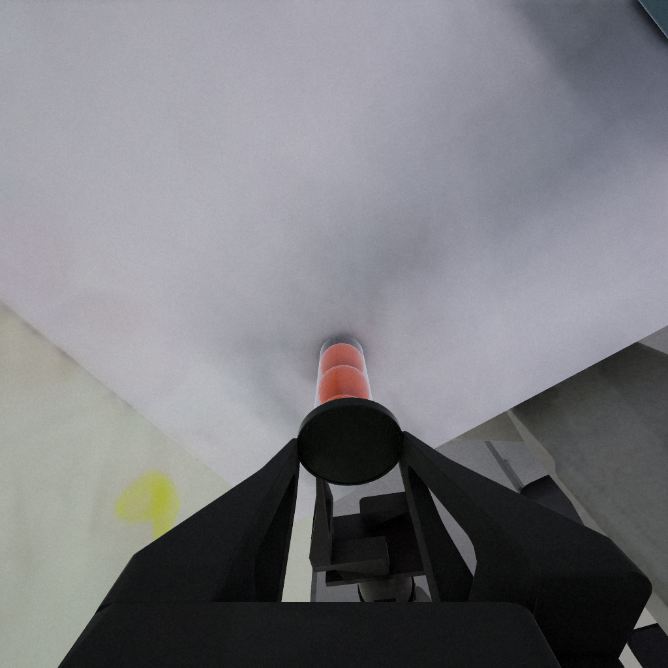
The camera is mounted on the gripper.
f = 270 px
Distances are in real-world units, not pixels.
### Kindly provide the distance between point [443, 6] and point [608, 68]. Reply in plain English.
About 0.127 metres apart.

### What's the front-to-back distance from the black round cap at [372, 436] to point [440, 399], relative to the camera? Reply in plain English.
Point [440, 399] is farther by 0.194 metres.

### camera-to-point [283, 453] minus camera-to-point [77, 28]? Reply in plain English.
About -0.084 metres.

